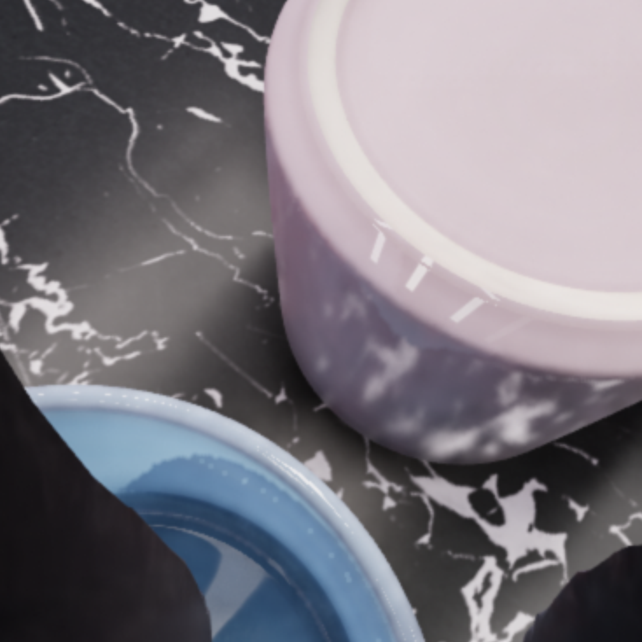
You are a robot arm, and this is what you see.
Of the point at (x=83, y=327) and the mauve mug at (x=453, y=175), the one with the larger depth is the point at (x=83, y=327).
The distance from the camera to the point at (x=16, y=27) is 23.5 centimeters.
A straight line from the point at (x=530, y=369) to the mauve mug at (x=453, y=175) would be 3.3 centimeters long.
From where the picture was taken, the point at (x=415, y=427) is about 16.3 centimeters away.
